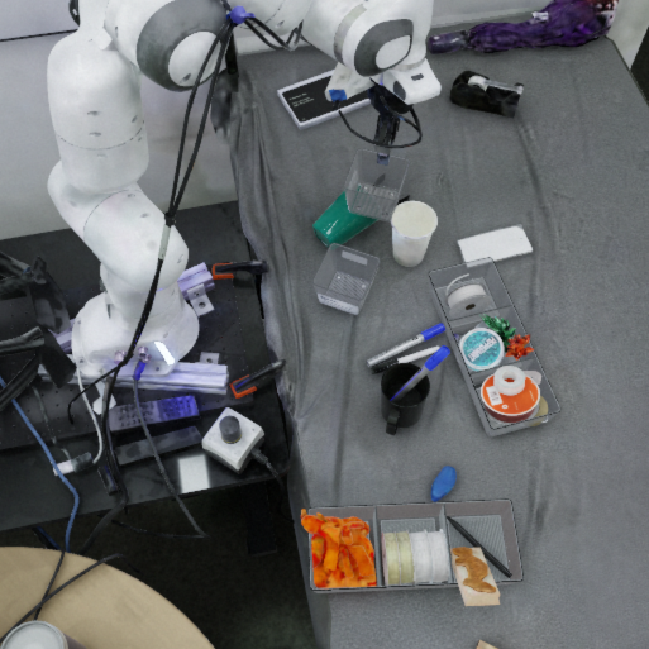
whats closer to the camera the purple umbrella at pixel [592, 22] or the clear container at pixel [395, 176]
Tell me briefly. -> That's the clear container.
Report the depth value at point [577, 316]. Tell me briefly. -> That's 1.51 m.
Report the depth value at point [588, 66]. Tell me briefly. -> Close to 1.84 m.
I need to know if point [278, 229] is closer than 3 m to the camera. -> yes
